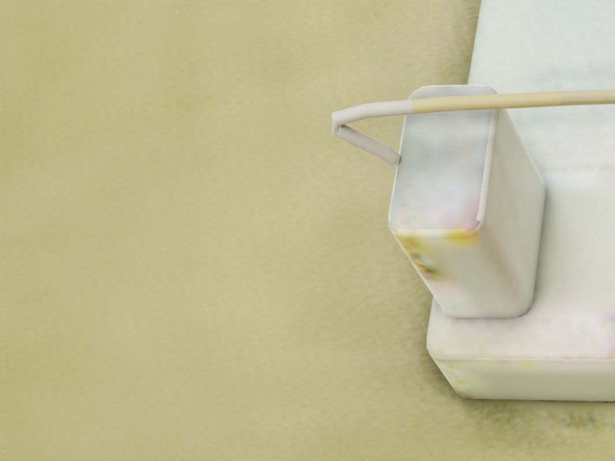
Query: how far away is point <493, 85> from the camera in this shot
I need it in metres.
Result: 0.627
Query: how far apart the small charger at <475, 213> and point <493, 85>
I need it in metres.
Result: 0.080
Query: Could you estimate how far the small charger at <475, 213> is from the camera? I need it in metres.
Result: 0.556
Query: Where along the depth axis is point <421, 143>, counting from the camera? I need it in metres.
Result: 0.570
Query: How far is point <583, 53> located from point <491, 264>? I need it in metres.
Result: 0.081
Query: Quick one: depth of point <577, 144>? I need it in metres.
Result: 0.610
